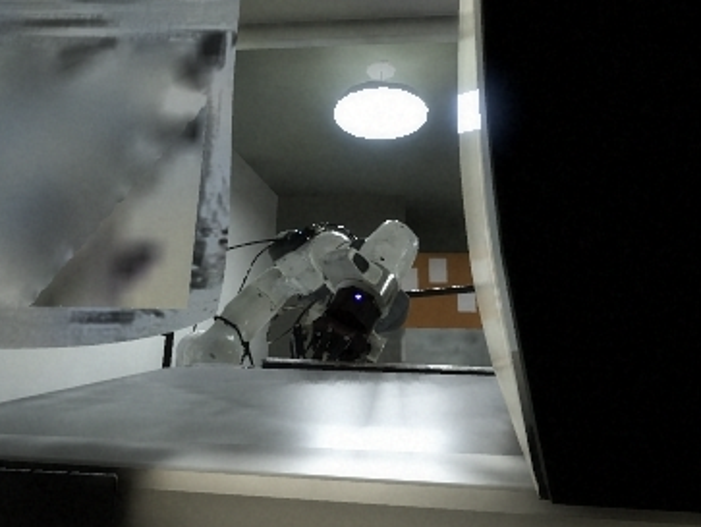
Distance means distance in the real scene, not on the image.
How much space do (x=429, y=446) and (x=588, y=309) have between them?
0.290 feet

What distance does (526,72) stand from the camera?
0.149 m

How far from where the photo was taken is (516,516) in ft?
0.450

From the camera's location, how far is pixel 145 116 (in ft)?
0.550

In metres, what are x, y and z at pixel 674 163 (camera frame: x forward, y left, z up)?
(0.139, -0.119, 0.038)

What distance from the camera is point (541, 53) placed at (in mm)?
150

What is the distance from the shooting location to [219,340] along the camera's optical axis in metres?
0.920

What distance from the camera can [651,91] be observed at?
14.3 centimetres

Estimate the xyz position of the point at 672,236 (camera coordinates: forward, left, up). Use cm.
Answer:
(13.6, -11.4, 1.1)

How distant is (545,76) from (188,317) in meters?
0.183

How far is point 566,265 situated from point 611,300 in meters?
0.018

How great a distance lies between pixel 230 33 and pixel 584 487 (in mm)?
217

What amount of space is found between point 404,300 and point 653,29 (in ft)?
1.952

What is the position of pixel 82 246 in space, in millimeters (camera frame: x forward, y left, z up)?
(163, 108, 9)

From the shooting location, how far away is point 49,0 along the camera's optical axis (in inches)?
7.14

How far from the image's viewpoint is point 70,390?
0.931ft

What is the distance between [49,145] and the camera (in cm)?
17.1
